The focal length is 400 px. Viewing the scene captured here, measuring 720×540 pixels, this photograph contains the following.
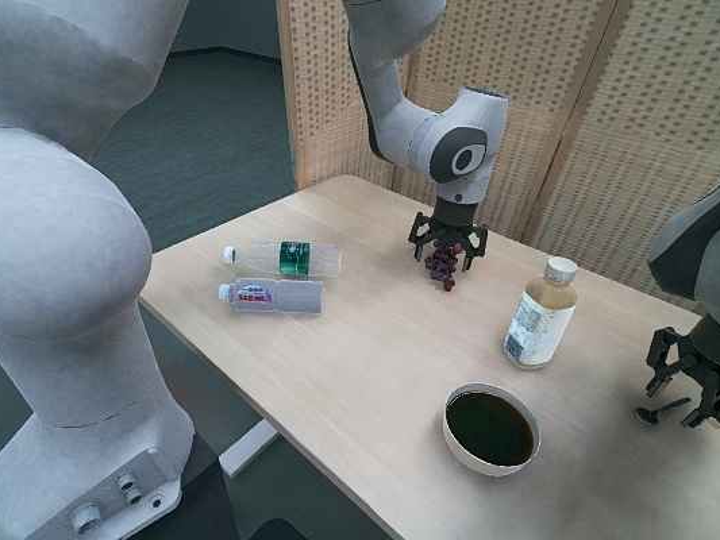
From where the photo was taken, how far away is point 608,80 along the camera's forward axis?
39.47 inches

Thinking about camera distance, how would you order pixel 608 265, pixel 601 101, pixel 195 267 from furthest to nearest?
pixel 608 265 → pixel 601 101 → pixel 195 267

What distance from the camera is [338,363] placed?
0.628m

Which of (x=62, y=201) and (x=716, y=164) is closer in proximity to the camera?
(x=62, y=201)

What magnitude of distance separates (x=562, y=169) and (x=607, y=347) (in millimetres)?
620

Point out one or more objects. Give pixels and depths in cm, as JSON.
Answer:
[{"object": "blue-grey bottle", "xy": [247, 296], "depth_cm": 66.6}, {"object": "black spoon", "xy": [649, 419], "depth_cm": 60.0}, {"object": "clear bottle", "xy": [273, 261], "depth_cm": 75.0}]

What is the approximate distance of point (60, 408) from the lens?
12.78 inches

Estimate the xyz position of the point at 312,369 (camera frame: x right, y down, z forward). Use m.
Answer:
(-0.074, 0.154, 0.615)

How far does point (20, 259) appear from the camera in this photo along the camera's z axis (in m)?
0.186

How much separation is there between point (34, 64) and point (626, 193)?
1229mm

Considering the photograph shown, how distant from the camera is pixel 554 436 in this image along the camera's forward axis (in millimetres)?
564

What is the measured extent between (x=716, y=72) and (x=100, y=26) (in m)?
1.146

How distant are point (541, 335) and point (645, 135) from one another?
2.345 feet

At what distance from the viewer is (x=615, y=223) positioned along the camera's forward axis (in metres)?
1.126

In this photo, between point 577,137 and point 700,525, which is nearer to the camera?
point 700,525

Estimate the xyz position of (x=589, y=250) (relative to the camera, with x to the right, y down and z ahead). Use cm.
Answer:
(66.2, -5.6, 119.8)

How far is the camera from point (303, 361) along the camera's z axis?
24.65 inches

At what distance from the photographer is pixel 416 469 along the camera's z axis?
0.508 m
